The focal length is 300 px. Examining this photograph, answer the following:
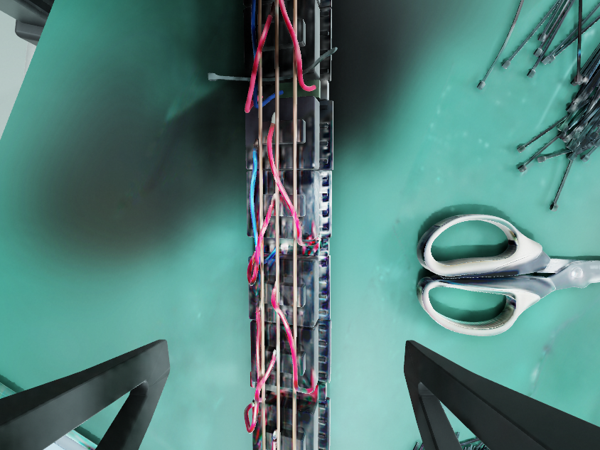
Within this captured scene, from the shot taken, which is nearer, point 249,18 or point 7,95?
point 249,18

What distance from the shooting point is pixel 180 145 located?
207mm

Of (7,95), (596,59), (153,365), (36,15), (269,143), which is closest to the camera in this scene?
(153,365)

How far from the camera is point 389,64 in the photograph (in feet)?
0.64

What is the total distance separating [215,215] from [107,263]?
0.08 meters

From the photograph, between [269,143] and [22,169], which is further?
[22,169]

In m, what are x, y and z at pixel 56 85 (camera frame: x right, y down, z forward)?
(-0.164, -0.095, 0.204)

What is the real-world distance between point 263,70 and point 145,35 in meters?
0.09

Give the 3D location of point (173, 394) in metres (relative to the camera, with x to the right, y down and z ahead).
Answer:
(-0.093, 0.125, 0.232)

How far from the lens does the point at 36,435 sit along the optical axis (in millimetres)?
65

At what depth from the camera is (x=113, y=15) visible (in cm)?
19.7

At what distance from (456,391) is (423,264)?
13.9cm

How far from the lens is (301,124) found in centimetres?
17.0

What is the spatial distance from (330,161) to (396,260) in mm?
87

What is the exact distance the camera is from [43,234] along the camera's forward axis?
21.8cm

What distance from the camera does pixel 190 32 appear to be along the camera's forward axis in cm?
19.7

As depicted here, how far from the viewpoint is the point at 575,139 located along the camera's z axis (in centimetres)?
19.9
